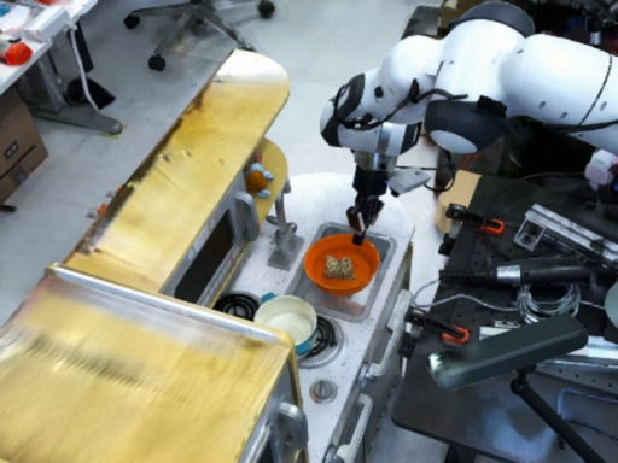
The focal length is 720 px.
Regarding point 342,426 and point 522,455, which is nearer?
point 522,455

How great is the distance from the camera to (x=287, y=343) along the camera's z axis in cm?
92.1

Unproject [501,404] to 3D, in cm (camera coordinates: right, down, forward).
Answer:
(30.0, 27.0, 112.8)

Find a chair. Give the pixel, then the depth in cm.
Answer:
(174,33), 315.2 cm

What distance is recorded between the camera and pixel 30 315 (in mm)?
988

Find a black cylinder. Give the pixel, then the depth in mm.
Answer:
(559, 269), 1224 mm

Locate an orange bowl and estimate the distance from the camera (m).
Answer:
(313, 267), 1.560 m

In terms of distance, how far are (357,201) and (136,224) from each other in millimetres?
534

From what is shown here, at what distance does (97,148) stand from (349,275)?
5.314ft

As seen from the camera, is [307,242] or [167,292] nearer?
[167,292]

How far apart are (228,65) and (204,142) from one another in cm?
23.1

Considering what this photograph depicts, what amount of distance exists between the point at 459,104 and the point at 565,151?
4.042ft

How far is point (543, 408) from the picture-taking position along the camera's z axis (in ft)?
2.689

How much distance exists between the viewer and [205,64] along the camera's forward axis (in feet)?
10.367

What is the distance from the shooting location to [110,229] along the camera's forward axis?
1117 mm

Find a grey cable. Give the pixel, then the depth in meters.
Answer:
(576, 296), 1.222 meters

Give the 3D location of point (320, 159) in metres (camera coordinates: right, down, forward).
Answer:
(0.043, -0.267, 2.692)

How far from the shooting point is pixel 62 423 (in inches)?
34.35

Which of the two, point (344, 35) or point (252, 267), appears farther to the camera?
point (344, 35)

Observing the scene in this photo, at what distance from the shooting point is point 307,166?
8.754 ft

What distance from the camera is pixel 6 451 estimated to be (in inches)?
33.53
